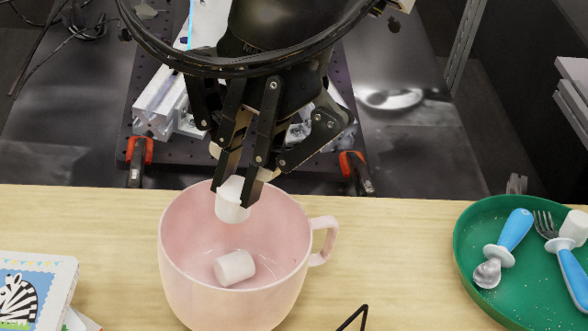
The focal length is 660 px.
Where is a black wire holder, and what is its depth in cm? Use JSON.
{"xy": [363, 325], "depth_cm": 55.8}
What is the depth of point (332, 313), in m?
0.594
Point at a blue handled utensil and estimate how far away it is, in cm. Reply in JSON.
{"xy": [508, 238], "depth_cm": 66.0}
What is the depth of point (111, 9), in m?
1.023
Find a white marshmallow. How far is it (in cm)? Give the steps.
Position in the image: (229, 214)
Opposite edges: (232, 174), (232, 224)
Size in the image = 224 - 174 = 50 px
Physical size ~ 3.8 cm
Depth = focal length * physical size / size in the image = 660 * 3.8 / 50 = 50.2 cm
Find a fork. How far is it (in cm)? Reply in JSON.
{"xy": [576, 279], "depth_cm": 63.0}
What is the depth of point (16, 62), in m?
2.098
